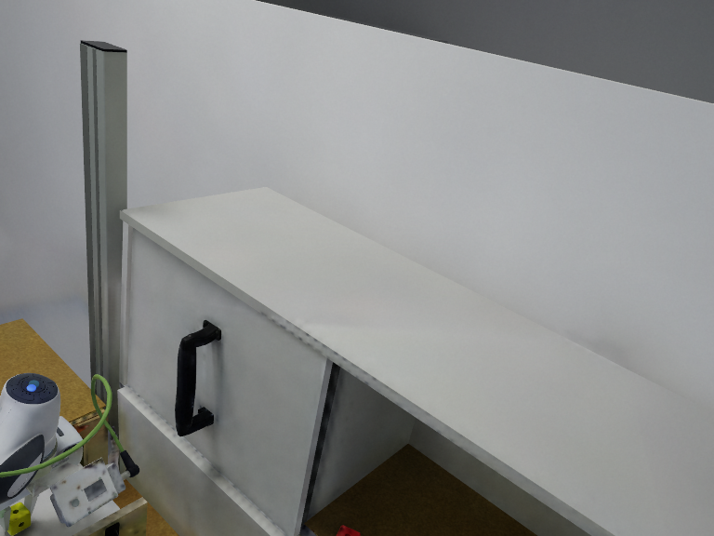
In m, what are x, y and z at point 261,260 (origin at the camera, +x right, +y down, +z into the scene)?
(-0.160, -0.013, 0.984)

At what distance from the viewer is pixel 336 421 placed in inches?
36.33

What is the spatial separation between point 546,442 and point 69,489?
2.330ft

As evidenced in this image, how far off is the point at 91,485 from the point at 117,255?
0.405 meters

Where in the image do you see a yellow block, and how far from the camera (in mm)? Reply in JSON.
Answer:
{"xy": [19, 523], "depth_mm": 1020}

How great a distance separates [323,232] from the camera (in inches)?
45.00

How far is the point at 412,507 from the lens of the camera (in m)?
1.064

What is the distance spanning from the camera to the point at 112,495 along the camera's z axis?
0.947 meters

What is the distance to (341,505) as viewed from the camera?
1.038 meters

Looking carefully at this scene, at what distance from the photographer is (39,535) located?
40.81 inches

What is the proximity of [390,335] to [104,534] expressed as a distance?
0.627 m

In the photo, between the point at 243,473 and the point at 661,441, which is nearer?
the point at 661,441

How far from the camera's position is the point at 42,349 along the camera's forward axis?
1340 millimetres

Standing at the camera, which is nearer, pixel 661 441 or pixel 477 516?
pixel 661 441

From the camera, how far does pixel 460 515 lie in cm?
107.0

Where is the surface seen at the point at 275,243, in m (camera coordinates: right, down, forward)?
(-0.146, -0.044, 1.055)

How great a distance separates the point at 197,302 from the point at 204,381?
0.146 metres

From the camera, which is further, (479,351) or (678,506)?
(479,351)
